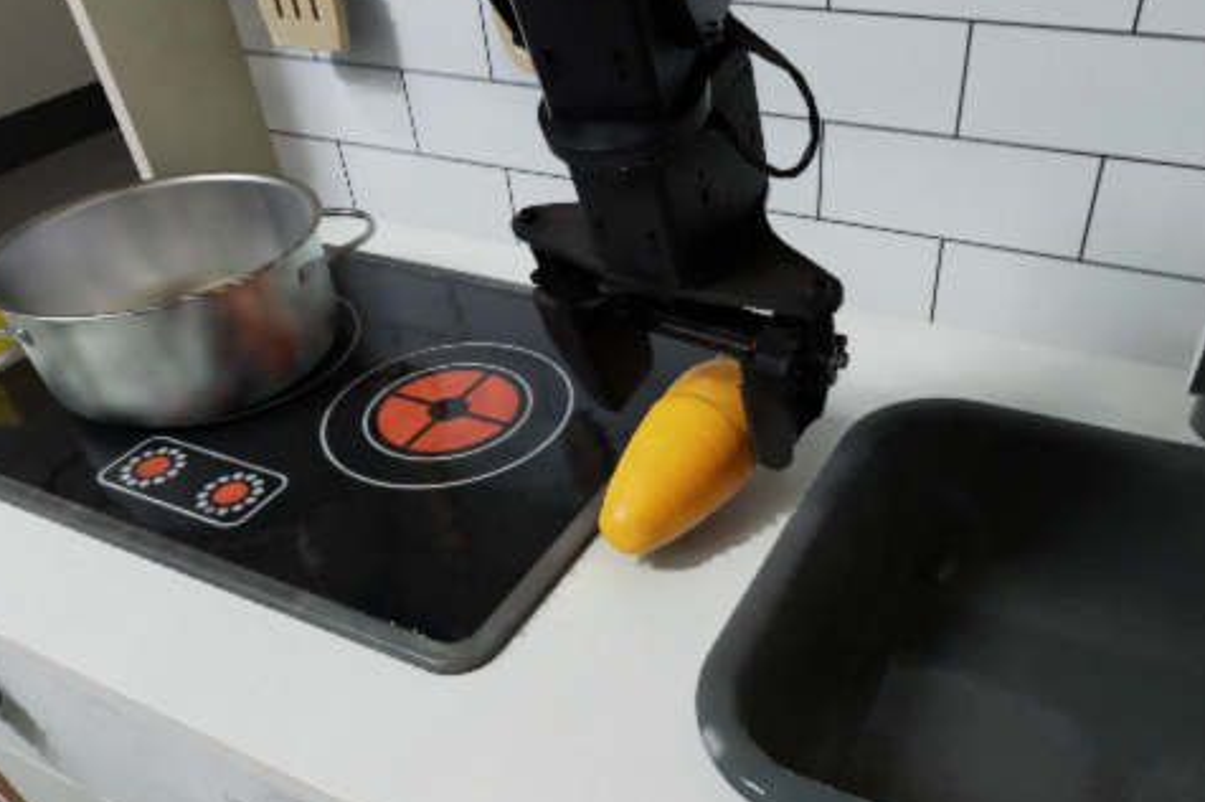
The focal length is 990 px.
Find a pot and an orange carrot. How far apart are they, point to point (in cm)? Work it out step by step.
Pot: pixel (117, 348), depth ≈ 32.9 cm
Orange carrot: pixel (655, 483), depth ≈ 28.3 cm
Gap in the image plane ≈ 18.5 cm
Depth gap = 32.9 - 28.3 = 4.6 cm
Straight-line distance = √(gap in the image plane² + depth gap²) = √(18.5² + 4.6²) = 19.1 cm
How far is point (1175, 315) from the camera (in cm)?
34.7
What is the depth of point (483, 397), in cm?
36.3
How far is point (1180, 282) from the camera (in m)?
0.340
